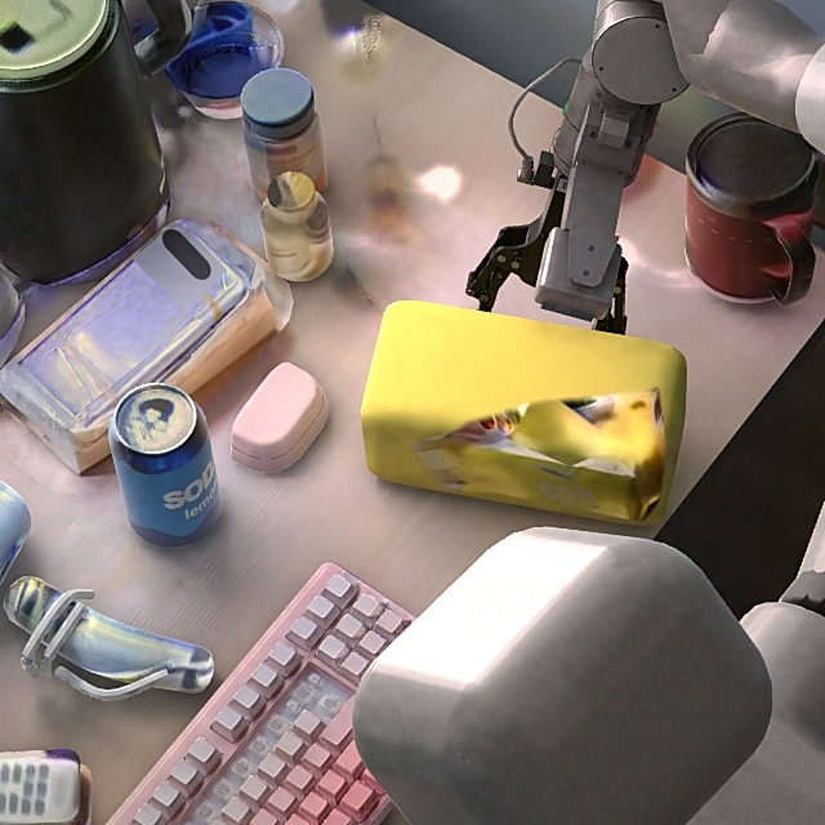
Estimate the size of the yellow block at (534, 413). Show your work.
Physical size ≈ 21.4 cm
Endpoints: (366, 384), (681, 439)
Apparent size = √((681 − 366)² + (439 − 384)²) = 320 px
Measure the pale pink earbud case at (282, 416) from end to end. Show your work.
Physical size ≈ 7.8 cm
Endpoints: (246, 466), (313, 377)
Apparent size = √((313 − 246)² + (466 − 377)²) = 111 px
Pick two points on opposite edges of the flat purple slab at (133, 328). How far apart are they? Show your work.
Physical size ≈ 17.4 cm
Endpoints: (43, 413), (216, 252)
Apparent size = √((216 − 43)² + (413 − 252)²) = 236 px
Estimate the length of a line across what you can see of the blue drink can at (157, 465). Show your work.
Physical size ≈ 6.4 cm
Endpoints: (117, 474), (212, 455)
Apparent size = √((212 − 117)² + (474 − 455)²) = 97 px
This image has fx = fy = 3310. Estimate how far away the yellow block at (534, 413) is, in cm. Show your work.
Distance = focal length × physical size / apparent size = 3310 × 21.4 / 320 = 221.4 cm
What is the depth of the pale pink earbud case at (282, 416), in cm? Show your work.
Distance = focal length × physical size / apparent size = 3310 × 7.8 / 111 = 232.6 cm
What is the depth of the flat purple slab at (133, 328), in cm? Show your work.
Distance = focal length × physical size / apparent size = 3310 × 17.4 / 236 = 244.0 cm
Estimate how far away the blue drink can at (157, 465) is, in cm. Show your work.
Distance = focal length × physical size / apparent size = 3310 × 6.4 / 97 = 218.4 cm
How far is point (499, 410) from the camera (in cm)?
219.6
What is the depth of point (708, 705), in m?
1.410
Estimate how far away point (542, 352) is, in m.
2.208
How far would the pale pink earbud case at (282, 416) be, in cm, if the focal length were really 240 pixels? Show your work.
Distance = focal length × physical size / apparent size = 240 × 7.8 / 111 = 16.9 cm
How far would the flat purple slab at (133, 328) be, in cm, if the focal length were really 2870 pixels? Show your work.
Distance = focal length × physical size / apparent size = 2870 × 17.4 / 236 = 211.6 cm
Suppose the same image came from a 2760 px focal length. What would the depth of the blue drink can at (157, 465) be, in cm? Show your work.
Distance = focal length × physical size / apparent size = 2760 × 6.4 / 97 = 182.1 cm
